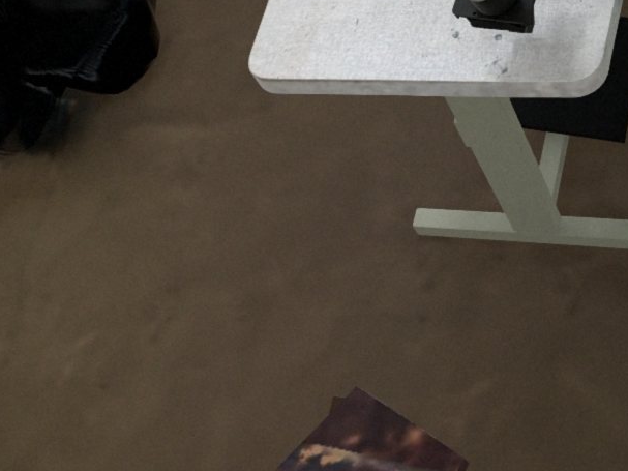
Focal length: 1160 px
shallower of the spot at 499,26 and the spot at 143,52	spot at 499,26
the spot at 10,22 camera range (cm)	275
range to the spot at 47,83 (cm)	286
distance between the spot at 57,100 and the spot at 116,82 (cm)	22
